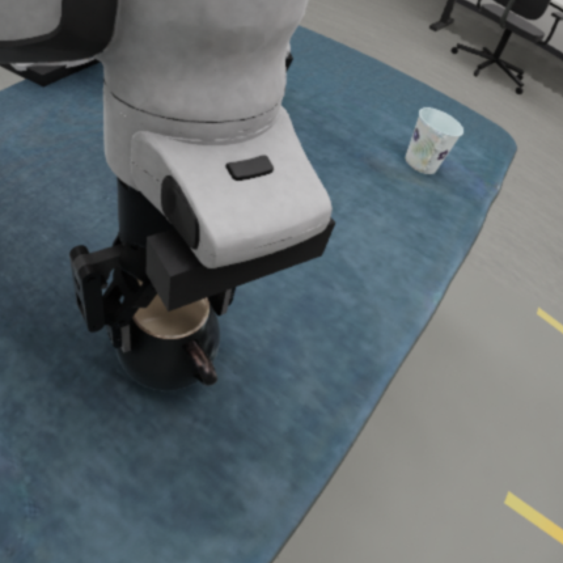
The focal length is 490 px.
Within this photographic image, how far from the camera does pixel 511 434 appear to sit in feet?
4.34

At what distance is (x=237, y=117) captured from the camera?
0.658ft

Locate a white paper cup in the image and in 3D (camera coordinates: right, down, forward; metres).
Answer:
(427, 156), at (0.213, -0.183, 0.682)

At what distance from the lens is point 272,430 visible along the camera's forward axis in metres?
0.40

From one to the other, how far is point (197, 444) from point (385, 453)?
0.95 meters

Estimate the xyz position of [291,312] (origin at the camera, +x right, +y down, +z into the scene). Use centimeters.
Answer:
(1.0, 3.0, 48.5)

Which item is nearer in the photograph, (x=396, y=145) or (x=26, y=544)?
(x=26, y=544)

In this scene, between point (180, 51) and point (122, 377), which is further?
point (122, 377)

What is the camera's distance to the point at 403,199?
0.65 m

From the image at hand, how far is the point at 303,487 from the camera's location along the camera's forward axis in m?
0.37

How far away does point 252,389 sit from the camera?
16.58 inches

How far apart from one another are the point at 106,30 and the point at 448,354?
4.797 ft

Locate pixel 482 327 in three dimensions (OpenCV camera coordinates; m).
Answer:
(0.683, 0.151, 1.571)

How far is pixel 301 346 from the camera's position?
1.515 feet

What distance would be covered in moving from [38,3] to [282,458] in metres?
0.36

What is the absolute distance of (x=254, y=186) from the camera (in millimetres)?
204

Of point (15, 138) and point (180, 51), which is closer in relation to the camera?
point (180, 51)

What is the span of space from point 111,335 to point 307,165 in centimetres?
19.6
